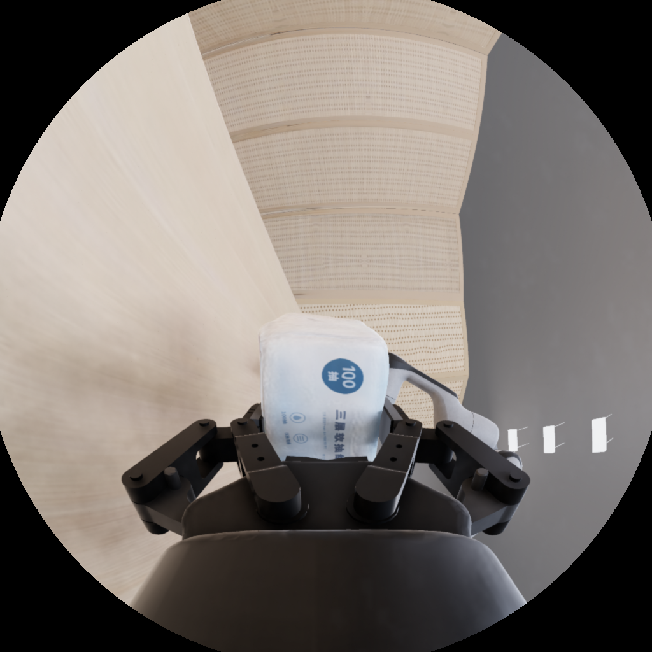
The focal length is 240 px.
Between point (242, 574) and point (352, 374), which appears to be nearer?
point (242, 574)

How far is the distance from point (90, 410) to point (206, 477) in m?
0.129

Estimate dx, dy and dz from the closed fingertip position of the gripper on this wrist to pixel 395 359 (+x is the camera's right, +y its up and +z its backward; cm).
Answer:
(17.4, -2.8, -42.6)

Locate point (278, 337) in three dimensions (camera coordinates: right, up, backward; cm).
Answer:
(-2.2, -0.5, -10.9)

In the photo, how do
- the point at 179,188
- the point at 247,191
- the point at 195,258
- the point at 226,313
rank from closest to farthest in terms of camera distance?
the point at 179,188 → the point at 195,258 → the point at 226,313 → the point at 247,191

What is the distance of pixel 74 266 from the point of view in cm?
9.8

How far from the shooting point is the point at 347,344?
4.45 inches

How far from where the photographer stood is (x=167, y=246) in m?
0.211

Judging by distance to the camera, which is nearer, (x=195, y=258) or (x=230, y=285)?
(x=195, y=258)

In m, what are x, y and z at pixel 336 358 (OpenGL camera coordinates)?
(0.005, -0.016, -0.114)

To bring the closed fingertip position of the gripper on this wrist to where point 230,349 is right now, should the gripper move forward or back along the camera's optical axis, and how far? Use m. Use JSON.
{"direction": "forward", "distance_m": 0.225}

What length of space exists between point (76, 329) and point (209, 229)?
24.5cm

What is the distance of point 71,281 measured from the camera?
0.096m

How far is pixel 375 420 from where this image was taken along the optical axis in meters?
0.122

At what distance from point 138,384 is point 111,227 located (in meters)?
0.144

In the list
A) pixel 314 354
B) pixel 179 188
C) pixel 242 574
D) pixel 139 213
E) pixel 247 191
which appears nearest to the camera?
pixel 242 574

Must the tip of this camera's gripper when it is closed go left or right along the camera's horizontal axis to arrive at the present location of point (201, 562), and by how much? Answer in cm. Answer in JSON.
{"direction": "left", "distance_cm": 1.6}

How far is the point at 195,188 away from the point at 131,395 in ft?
0.872

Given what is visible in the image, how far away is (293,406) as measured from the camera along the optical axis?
0.378 feet

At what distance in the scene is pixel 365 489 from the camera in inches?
1.98

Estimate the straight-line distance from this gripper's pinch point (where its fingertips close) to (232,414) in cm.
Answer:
27.5

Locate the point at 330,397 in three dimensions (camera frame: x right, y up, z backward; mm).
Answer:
(2, -37, -117)

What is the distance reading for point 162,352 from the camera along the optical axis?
206mm

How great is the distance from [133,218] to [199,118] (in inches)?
8.31

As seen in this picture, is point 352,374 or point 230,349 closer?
point 352,374

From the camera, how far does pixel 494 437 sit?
1.476ft

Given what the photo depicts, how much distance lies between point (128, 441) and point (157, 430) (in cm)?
4.2
